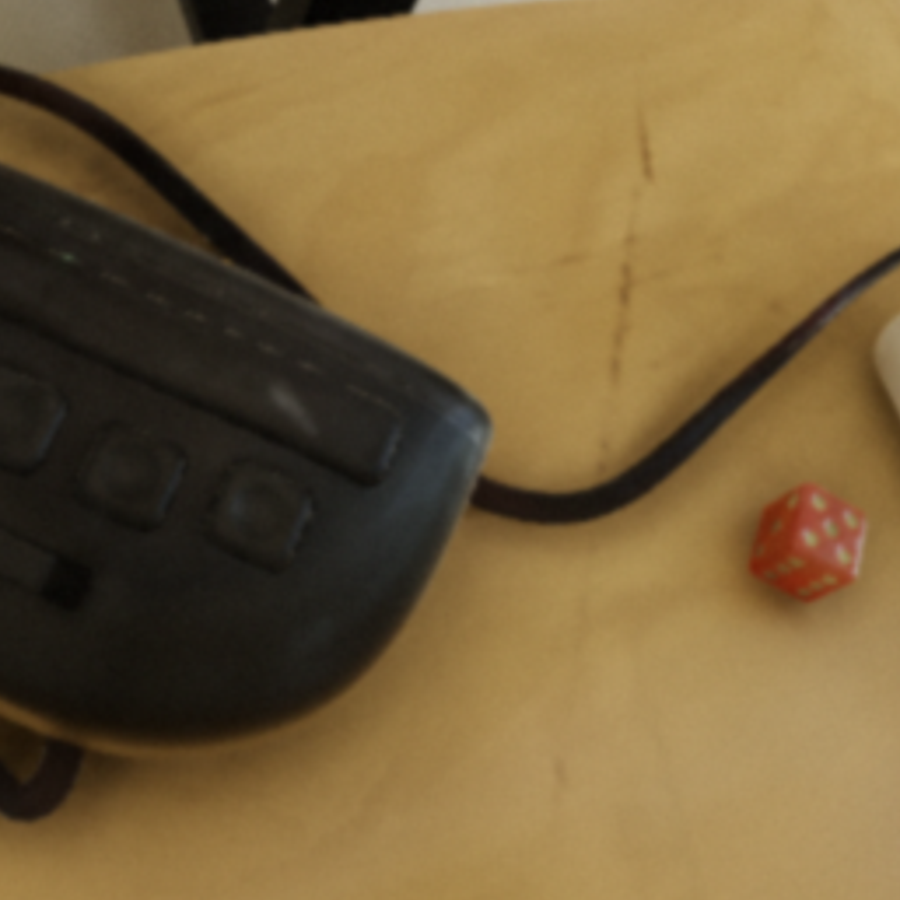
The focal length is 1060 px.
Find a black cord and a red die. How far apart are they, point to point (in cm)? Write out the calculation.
Black cord: pixel (12, 796), depth ≈ 12.0 cm
Red die: pixel (817, 534), depth ≈ 18.1 cm
Offset across the image ≈ 12.1 cm
Depth offset = 18.1 - 12.0 = 6.1 cm
Total distance = sqrt(offset across the image^2 + depth offset^2) = sqrt(12.1^2 + 6.1^2) = 13.6 cm
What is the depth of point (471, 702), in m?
0.158
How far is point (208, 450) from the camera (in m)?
0.117
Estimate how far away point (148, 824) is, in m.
0.130
